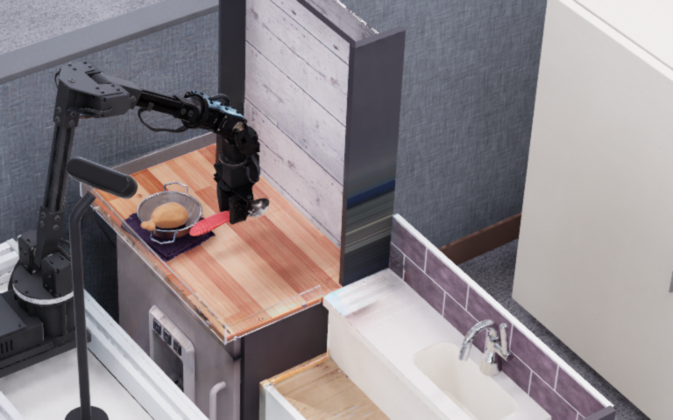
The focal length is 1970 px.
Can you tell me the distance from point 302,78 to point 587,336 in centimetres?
88.9

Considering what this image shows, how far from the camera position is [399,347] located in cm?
272.7

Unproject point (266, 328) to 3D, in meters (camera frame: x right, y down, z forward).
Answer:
(-0.098, 0.168, 2.778)

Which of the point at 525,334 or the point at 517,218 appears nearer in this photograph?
the point at 525,334

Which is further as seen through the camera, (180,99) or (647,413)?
(647,413)

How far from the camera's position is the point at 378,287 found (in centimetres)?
282.6

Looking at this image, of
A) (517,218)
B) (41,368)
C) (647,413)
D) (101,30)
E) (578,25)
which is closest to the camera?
(41,368)

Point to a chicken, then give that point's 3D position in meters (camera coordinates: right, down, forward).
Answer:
(172,213), at (-0.240, 0.004, 2.870)

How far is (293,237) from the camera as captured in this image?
9.542 ft

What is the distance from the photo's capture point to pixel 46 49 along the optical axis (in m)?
2.90

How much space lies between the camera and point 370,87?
103.51 inches

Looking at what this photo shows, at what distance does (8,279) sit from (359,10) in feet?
2.45

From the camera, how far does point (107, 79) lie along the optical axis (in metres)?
2.56

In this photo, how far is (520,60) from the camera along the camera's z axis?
3.53 meters

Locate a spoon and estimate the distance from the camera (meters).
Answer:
[209,222], 2.840 meters

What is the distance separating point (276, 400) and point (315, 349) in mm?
108

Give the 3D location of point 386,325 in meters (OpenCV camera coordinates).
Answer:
(0.071, 0.162, 2.763)

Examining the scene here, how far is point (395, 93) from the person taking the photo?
8.744 feet

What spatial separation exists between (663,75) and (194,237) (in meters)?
0.76
